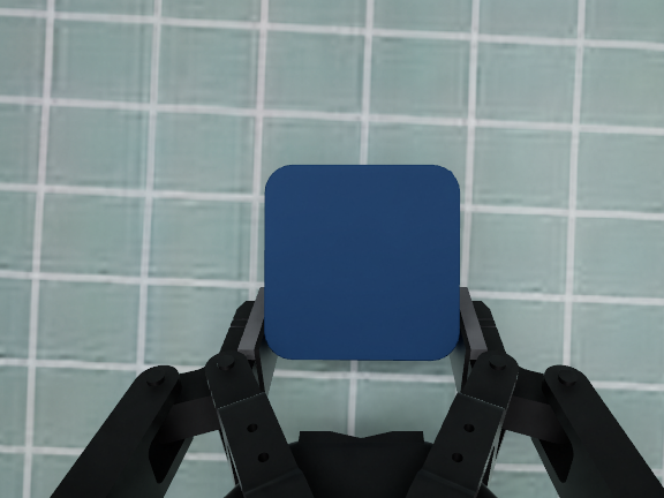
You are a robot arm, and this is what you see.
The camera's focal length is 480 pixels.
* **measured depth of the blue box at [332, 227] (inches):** 6.0
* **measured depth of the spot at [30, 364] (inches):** 8.9
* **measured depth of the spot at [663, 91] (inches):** 8.3
